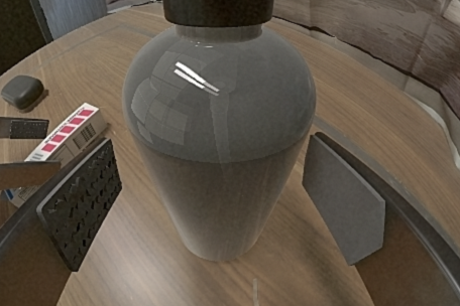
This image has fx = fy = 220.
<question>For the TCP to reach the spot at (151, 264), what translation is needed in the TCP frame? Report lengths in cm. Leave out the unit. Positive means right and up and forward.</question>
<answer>(-4.8, -10.1, 2.6)</answer>
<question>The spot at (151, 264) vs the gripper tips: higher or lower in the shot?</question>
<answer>Lower.</answer>
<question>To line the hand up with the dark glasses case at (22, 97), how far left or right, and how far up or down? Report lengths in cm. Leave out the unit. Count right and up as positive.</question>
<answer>(-32.4, 3.2)</answer>
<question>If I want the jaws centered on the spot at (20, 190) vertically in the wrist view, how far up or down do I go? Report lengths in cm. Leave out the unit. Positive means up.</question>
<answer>-5.4</answer>
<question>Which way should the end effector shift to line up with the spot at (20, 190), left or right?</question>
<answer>left</answer>
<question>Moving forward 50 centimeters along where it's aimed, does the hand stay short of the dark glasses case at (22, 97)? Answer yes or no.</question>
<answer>No.</answer>
